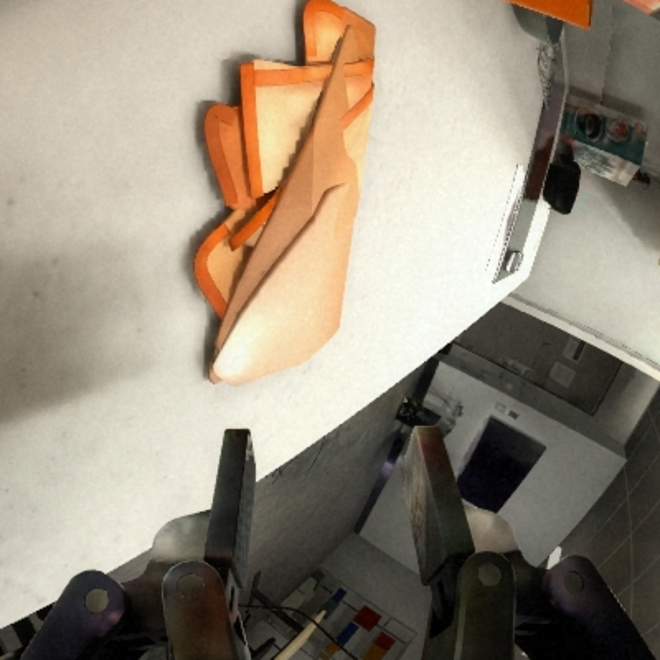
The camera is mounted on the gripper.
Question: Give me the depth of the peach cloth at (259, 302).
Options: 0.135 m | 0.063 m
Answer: 0.135 m

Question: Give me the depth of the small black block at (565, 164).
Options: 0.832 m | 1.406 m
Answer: 0.832 m

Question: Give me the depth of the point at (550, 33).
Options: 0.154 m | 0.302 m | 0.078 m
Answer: 0.302 m

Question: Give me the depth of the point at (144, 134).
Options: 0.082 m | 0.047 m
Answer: 0.082 m

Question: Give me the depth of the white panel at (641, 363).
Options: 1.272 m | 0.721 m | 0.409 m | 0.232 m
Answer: 1.272 m

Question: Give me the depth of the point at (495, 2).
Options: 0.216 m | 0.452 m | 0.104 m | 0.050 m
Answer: 0.216 m

